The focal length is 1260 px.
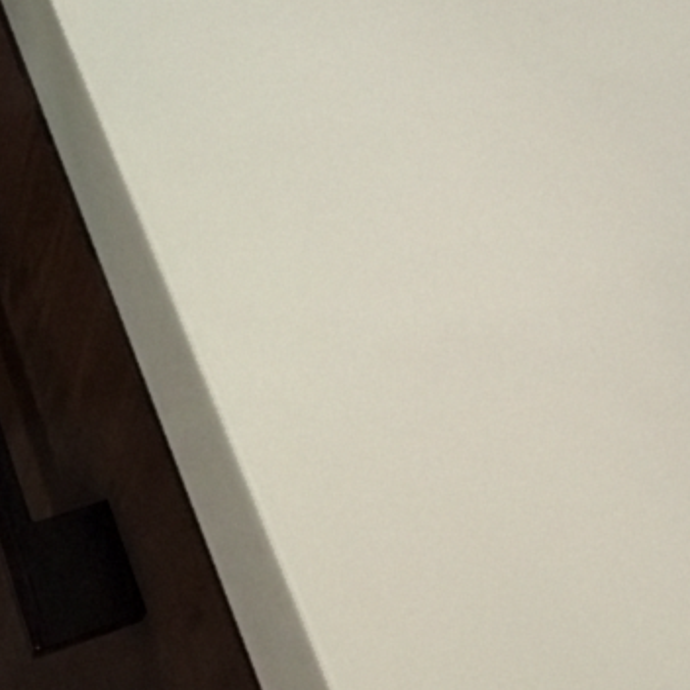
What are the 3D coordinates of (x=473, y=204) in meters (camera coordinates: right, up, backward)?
(0.032, 0.035, -0.317)

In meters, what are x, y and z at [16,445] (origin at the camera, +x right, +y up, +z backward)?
(-0.125, -0.038, -0.491)

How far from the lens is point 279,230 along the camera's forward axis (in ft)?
0.967

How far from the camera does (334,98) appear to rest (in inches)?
12.62

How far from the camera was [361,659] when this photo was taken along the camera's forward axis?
0.250 meters

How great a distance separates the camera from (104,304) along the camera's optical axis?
32.8 cm

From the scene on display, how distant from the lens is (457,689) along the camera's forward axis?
0.253 meters

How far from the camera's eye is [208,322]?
0.909ft

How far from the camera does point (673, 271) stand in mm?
325

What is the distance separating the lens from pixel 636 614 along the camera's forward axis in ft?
0.895

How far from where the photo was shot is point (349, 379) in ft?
0.920

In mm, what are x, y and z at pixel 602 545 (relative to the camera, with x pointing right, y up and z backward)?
(56, -43, -279)
